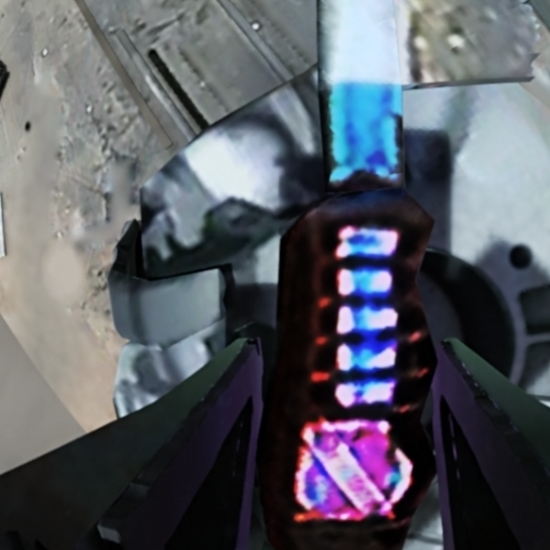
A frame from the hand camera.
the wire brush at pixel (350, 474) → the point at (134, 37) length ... 30.0 centimetres
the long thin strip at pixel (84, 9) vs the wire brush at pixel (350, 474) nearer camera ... the wire brush
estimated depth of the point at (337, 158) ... 8.4 centimetres
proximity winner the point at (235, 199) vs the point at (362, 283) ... the point at (362, 283)
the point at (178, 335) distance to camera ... 15.4 centimetres
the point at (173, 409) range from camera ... 6.5 centimetres
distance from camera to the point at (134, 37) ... 26.5 centimetres
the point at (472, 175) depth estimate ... 14.6 centimetres
